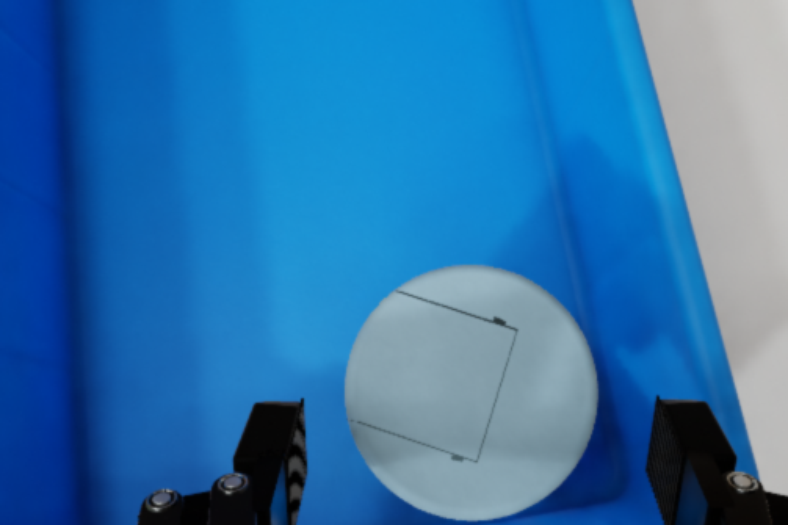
* **L/R of the surface at <339, 325> w.r.t. gripper:** Left.
* **planar fingertip move to the surface at <749, 101>:** 9 centimeters to the right, then 3 centimeters up.
* **distance from camera to the surface at <749, 101>:** 27 centimeters.
* **forward TCP travel left to the surface at <339, 325>:** 9 centimeters.
